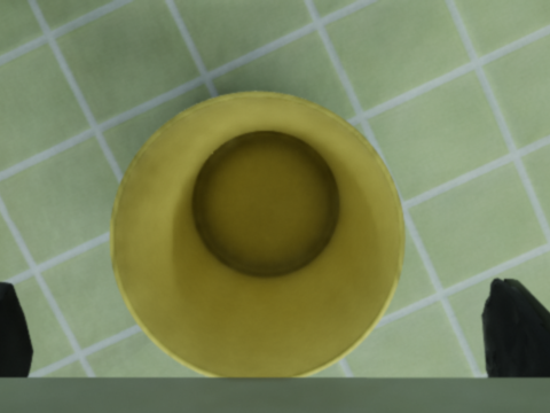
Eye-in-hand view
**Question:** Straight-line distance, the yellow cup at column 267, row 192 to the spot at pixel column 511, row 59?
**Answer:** about 109 millimetres

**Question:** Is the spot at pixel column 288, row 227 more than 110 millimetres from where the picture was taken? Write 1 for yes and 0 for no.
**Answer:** 1

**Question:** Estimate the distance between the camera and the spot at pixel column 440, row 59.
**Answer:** about 269 millimetres

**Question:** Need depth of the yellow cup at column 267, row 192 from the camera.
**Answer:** about 254 millimetres

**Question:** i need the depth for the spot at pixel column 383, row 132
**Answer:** about 273 millimetres

